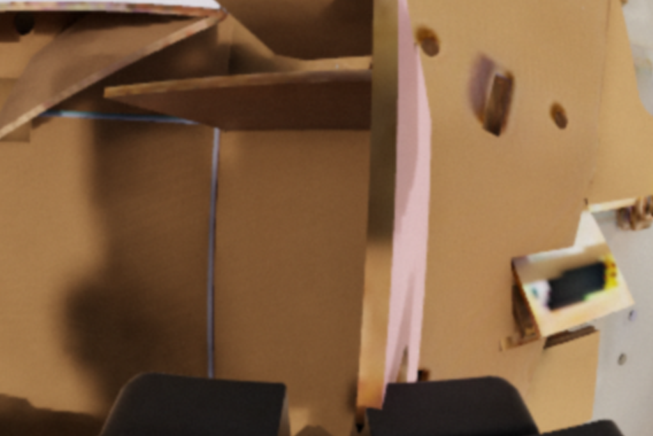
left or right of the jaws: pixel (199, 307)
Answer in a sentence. To reach pixel (199, 307), the hand has to go left.
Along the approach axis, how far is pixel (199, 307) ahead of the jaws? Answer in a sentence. The approach depth from the fingertips to pixel (199, 307) is about 2.2 inches.
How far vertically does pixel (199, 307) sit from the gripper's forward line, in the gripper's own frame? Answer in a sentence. According to the wrist camera, pixel (199, 307) sits relative to the claw's center line at 0.7 inches up.
